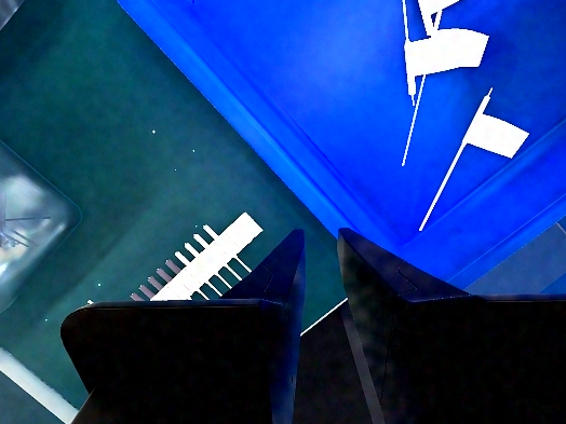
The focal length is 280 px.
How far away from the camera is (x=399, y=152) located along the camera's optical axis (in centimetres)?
15.4

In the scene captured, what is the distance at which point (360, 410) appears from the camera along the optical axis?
0.313m

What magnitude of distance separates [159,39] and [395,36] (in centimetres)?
11.4

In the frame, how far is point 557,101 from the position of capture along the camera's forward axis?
0.477 feet

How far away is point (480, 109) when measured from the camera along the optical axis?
146 mm

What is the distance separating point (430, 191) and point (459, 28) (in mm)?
83

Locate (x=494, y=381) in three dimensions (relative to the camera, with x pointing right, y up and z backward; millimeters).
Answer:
(29, -23, -38)

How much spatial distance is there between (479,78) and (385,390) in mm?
157

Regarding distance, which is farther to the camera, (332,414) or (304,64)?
(332,414)

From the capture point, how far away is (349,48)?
0.472 feet

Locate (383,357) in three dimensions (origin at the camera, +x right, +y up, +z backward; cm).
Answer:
(2.5, -3.6, -6.8)

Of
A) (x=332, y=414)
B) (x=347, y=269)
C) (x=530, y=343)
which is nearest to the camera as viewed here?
(x=530, y=343)

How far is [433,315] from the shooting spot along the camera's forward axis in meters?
0.045

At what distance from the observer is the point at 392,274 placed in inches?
2.64

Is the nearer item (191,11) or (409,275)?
(409,275)

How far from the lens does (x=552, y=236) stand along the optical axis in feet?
1.399

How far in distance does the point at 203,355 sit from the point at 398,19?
0.170 m
